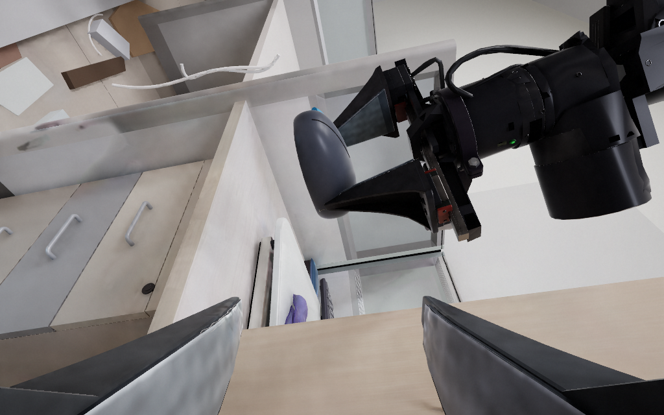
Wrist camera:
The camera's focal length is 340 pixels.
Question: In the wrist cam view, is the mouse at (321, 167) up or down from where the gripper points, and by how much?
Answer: Moving 34 mm up aligns it.

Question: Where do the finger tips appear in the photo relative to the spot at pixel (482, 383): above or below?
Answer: In the photo, the finger tips are above the spot at pixel (482, 383).

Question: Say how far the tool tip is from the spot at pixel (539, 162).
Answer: 219 mm, roughly.

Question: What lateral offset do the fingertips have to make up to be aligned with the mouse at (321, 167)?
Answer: It comes to 7 mm left.

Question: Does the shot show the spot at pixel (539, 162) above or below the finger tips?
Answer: The spot at pixel (539, 162) appears above the finger tips in the shot.

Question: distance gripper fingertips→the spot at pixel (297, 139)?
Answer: Distance is 144 mm.

